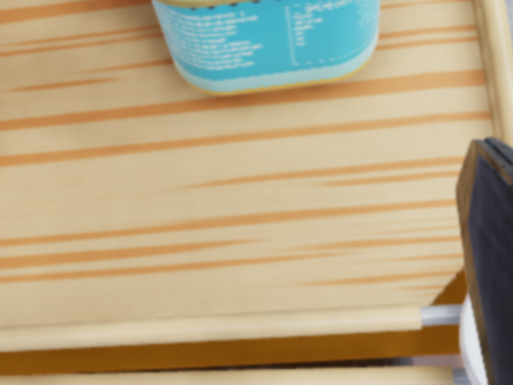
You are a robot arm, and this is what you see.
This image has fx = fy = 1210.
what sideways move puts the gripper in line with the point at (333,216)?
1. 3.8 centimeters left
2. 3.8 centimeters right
2.
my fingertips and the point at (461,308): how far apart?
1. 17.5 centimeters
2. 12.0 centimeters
2.
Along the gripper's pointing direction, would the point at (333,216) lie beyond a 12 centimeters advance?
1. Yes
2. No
2.
